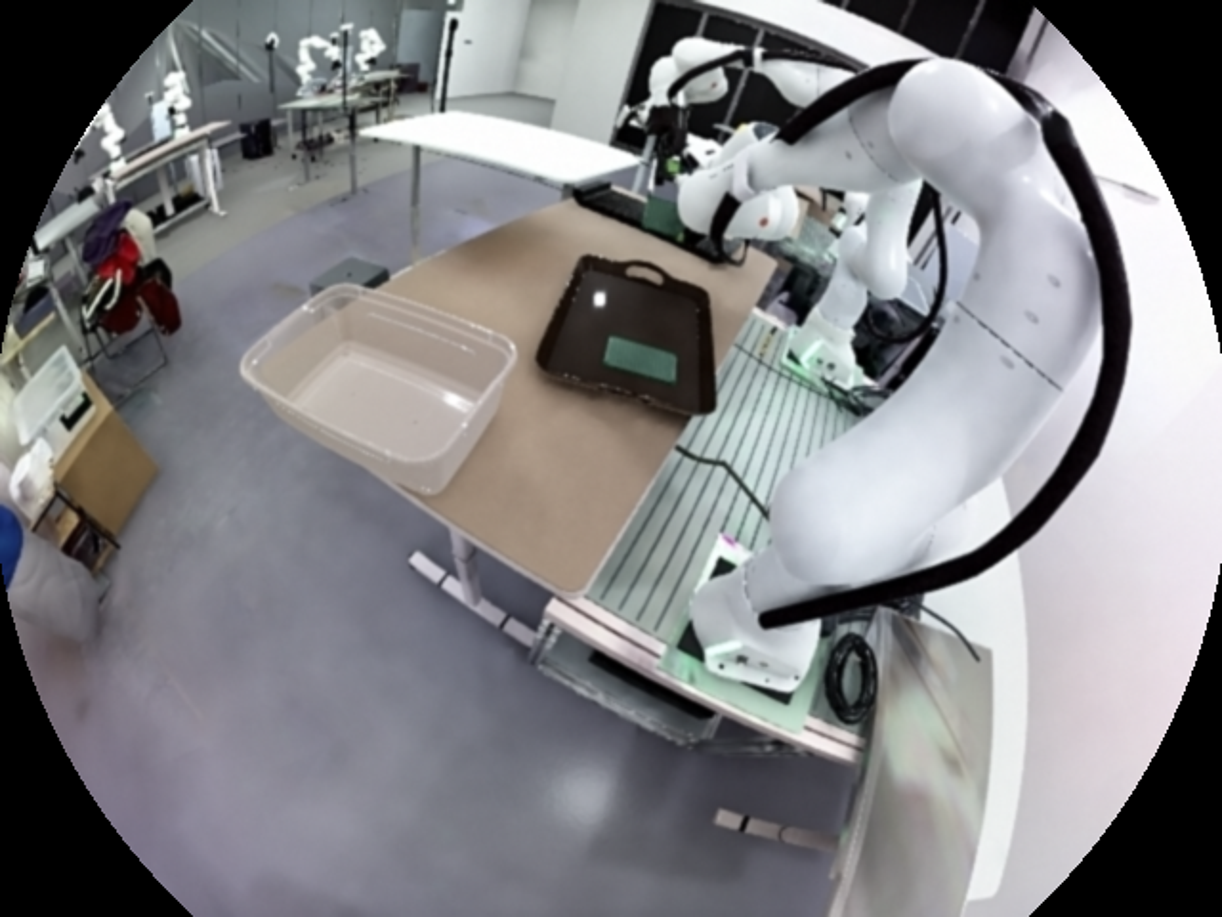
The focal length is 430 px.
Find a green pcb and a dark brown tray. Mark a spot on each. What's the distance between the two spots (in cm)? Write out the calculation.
Green pcb: at (617, 348), depth ≈ 69.4 cm
Dark brown tray: at (592, 321), depth ≈ 72.7 cm
Difference across the image ≈ 7.2 cm
Depth difference = 72.7 - 69.4 = 3.3 cm
Straight-line distance = sqrt(difference across the image^2 + depth difference^2) = sqrt(7.2^2 + 3.3^2) = 7.9 cm
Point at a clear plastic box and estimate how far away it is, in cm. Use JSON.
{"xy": [428, 390], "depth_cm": 55.4}
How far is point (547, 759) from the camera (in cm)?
104.6
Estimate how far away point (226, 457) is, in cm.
128.7
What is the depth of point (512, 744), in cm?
105.1
